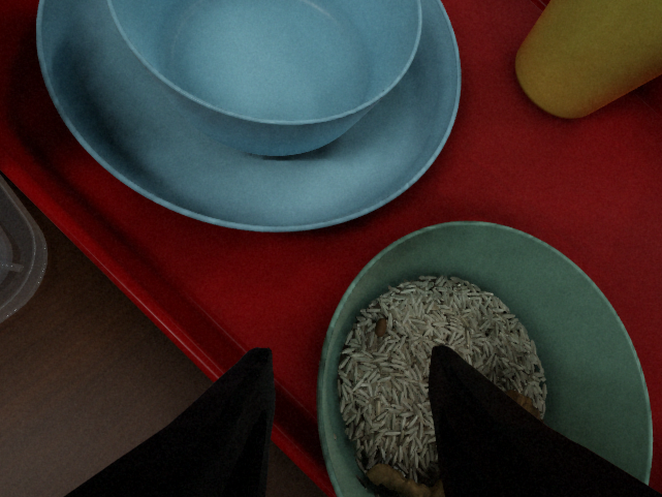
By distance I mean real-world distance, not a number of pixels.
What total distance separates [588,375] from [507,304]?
4.0cm

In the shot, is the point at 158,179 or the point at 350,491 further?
the point at 158,179

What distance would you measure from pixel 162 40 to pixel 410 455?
0.674 ft

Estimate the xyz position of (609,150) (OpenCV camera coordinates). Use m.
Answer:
(0.162, -0.057, 0.237)

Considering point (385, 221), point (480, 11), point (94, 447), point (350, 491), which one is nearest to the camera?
point (350, 491)

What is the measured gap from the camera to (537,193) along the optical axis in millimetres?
218

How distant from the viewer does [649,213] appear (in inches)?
9.07

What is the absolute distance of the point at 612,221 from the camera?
0.223m

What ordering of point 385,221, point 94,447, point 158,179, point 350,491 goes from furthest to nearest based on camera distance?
point 385,221 > point 158,179 > point 94,447 > point 350,491

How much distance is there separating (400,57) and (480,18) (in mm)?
112

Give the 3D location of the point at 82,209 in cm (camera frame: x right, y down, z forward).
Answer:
(-9.9, -1.6, 16.2)

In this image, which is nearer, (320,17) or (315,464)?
(315,464)

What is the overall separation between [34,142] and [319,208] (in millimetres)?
124

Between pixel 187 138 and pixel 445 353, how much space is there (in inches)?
5.85

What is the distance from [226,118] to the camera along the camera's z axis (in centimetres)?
13.9

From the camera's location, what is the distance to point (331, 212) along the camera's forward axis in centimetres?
18.4

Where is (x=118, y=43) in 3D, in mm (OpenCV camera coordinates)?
(-98, -94, 187)

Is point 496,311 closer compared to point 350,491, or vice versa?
point 350,491

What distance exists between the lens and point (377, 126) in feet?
0.670

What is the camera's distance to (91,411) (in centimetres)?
15.4

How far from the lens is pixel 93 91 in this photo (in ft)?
0.584

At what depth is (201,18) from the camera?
0.196 m

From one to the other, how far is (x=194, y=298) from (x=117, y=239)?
0.038 m
